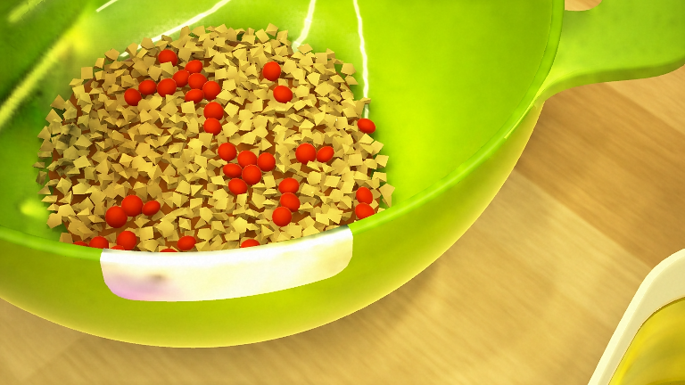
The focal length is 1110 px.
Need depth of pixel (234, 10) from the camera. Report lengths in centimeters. 37.6 centimetres
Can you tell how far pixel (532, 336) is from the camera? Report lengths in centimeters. 32.1 centimetres
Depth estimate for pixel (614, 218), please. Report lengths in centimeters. 34.8 centimetres
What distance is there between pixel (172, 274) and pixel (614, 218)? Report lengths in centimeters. 17.0 centimetres
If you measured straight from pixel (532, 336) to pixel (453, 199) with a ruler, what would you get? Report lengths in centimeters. 9.1 centimetres
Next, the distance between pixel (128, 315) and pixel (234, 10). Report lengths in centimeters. 16.1 centimetres
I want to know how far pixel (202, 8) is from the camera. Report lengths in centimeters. 37.6 centimetres
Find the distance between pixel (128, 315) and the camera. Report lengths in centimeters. 24.3 centimetres
